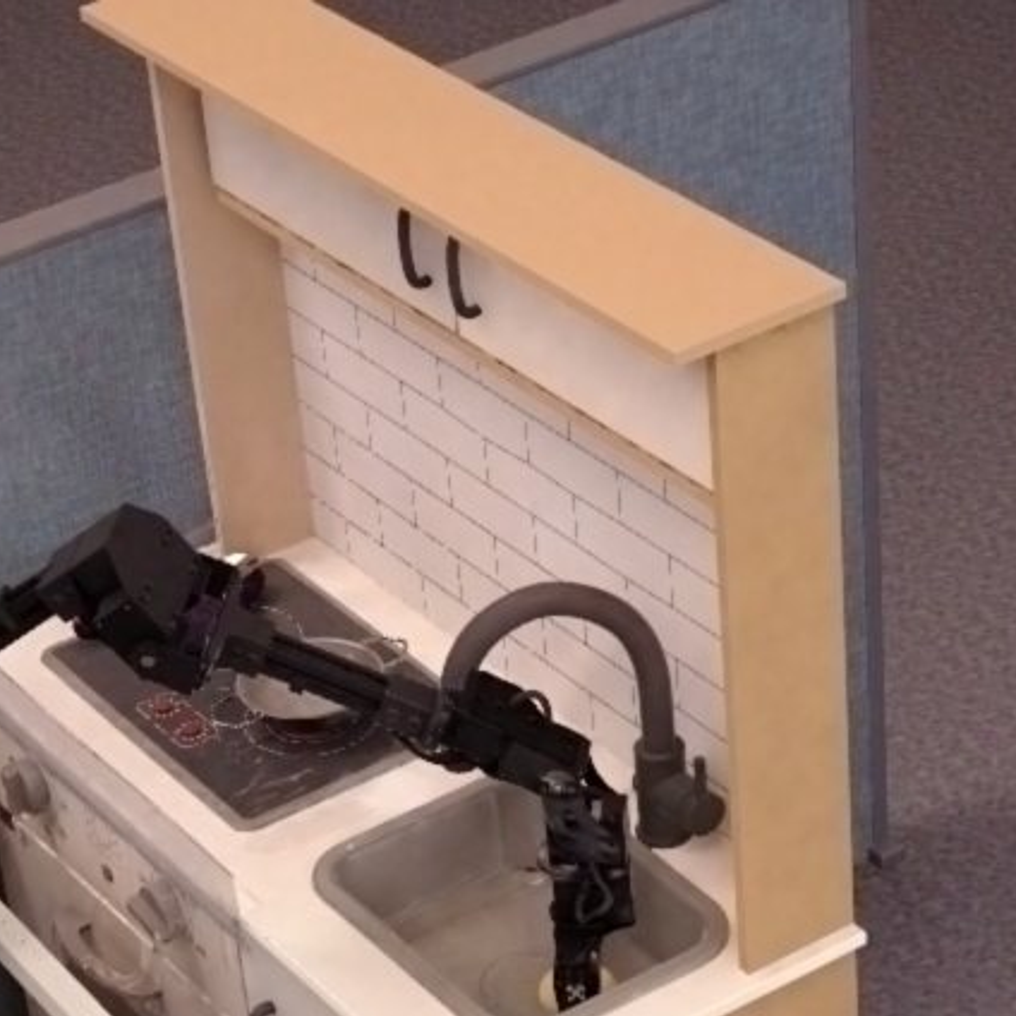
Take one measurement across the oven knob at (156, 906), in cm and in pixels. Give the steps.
Actual size ≈ 4.1 cm
Edge pixels: (141, 889), (181, 936)
Size in the image = √((181 − 141)² + (936 − 889)²) = 62 px
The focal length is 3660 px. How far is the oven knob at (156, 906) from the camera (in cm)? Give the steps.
Distance = focal length × actual size / size in the image = 3660 × 4.1 / 62 = 242.0 cm
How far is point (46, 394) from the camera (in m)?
2.600
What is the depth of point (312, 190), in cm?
232.1
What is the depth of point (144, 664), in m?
2.088
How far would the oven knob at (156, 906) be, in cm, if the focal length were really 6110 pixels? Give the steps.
Distance = focal length × actual size / size in the image = 6110 × 4.1 / 62 = 404.0 cm
